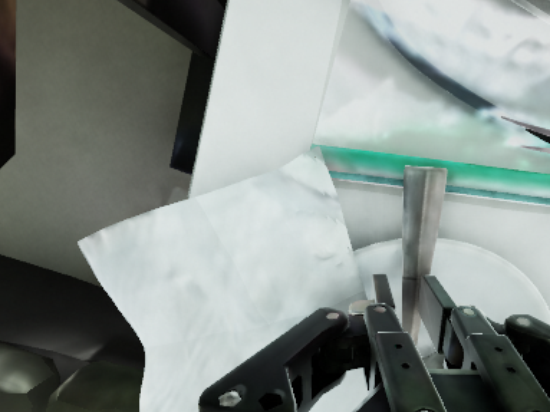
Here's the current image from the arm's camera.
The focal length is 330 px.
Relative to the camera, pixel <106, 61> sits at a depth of 99.6cm.
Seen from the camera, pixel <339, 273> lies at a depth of 15.6cm.
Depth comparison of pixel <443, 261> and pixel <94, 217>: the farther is pixel <94, 217>.
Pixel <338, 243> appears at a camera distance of 15.1cm.
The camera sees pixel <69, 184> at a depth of 108.2cm.
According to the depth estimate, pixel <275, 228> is 15.8cm from the camera.
